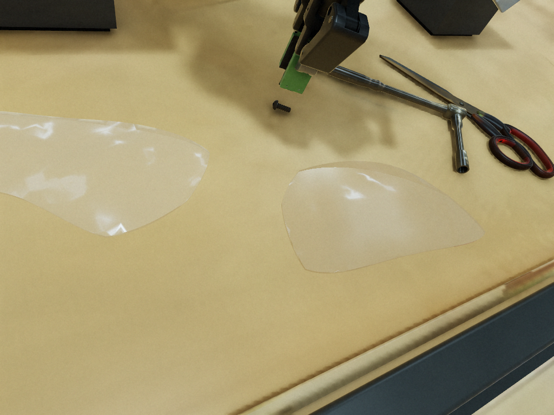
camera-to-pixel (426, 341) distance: 0.225 m
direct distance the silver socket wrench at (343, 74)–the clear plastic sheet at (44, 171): 0.331 m
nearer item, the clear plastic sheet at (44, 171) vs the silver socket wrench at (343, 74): the clear plastic sheet
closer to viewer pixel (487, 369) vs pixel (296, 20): pixel (487, 369)
